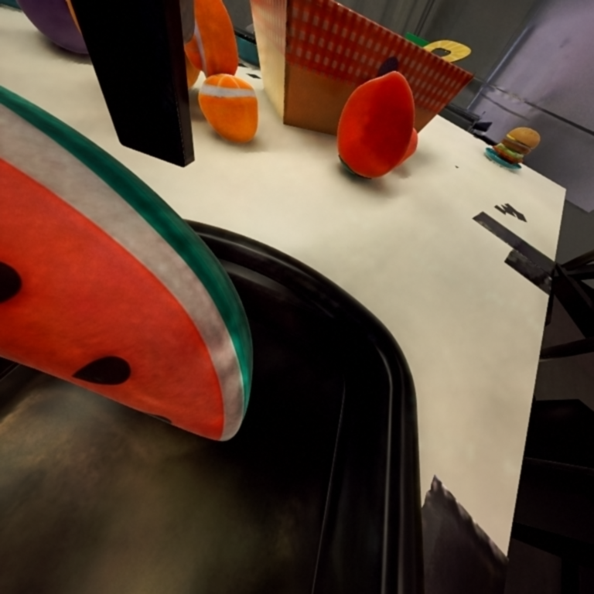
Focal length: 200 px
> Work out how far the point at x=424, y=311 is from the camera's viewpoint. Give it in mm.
140 millimeters
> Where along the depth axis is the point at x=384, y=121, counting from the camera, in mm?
175 millimeters
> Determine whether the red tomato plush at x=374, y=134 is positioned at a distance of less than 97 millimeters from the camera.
no
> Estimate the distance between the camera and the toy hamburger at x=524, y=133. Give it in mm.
455 millimeters
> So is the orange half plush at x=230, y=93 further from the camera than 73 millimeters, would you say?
yes
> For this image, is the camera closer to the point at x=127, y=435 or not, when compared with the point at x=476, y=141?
yes
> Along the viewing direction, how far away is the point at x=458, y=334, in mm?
137 millimeters
